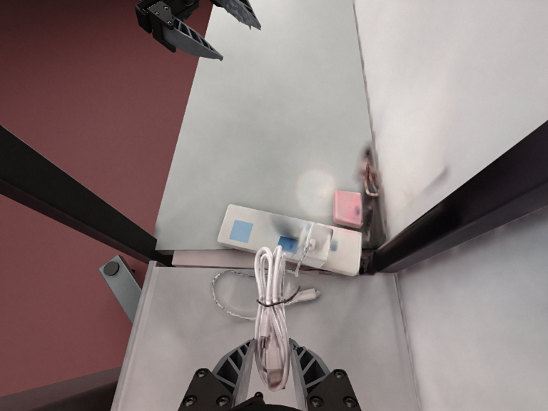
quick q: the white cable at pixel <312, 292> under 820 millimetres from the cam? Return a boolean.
true
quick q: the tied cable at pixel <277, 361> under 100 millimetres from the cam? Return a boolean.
false
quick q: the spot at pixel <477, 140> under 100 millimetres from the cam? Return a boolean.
false
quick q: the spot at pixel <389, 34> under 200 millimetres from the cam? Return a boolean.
false
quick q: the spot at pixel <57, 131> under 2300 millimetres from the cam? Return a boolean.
true
